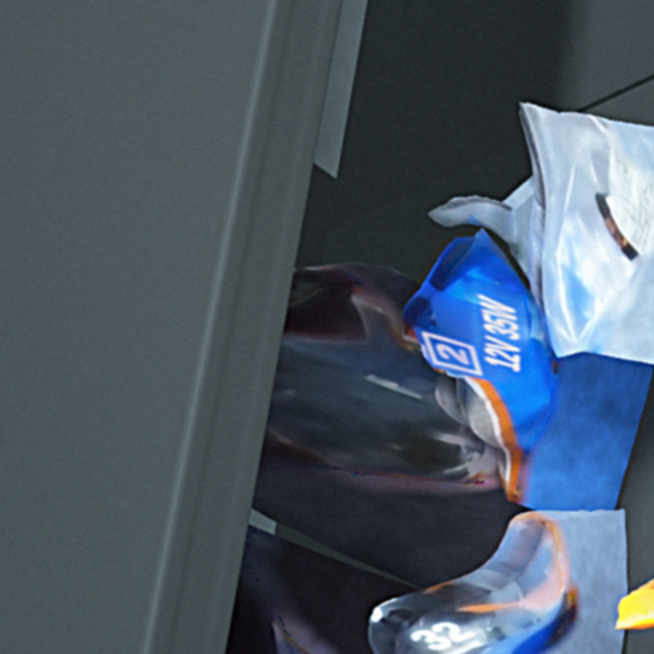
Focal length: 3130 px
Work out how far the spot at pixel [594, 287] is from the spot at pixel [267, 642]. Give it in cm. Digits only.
20
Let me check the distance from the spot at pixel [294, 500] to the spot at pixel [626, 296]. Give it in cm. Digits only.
19
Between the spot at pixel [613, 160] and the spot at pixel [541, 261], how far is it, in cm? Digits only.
6
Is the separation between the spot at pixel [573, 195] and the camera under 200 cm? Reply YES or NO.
YES
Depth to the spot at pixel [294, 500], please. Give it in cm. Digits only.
137
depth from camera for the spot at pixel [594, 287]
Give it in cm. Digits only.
128
